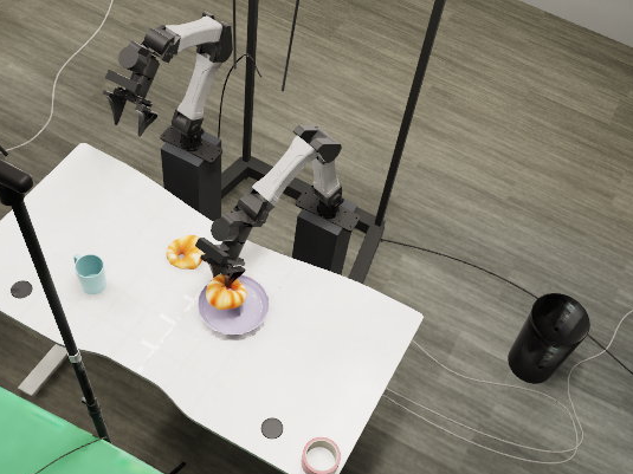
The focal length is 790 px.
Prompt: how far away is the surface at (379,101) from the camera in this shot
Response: roughly 3.77 m

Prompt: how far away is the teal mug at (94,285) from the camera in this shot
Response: roughly 2.15 m

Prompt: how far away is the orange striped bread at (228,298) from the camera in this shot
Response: roughly 2.12 m

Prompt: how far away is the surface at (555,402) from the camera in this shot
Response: roughly 2.92 m

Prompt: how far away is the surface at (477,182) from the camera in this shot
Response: roughly 3.53 m

